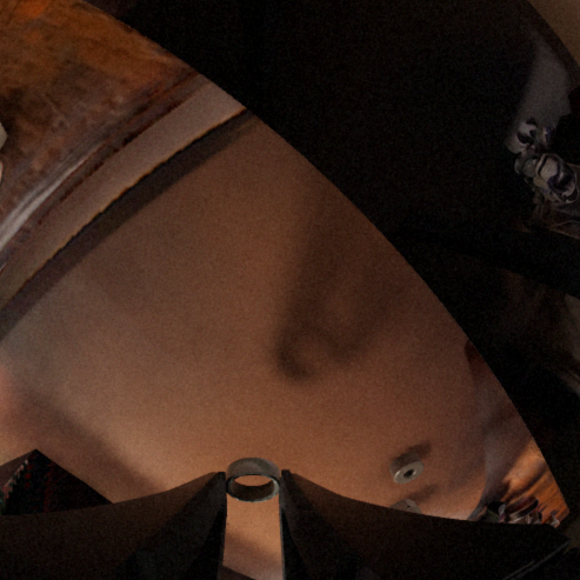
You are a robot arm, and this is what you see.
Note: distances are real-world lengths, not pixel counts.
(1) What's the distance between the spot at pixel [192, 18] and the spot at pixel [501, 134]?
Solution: about 111.3cm
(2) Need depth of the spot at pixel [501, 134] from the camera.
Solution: about 83.5cm
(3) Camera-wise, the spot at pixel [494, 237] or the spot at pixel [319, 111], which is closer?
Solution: the spot at pixel [494, 237]
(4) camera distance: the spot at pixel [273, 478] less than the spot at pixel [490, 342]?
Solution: yes
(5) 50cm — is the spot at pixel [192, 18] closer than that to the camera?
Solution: no
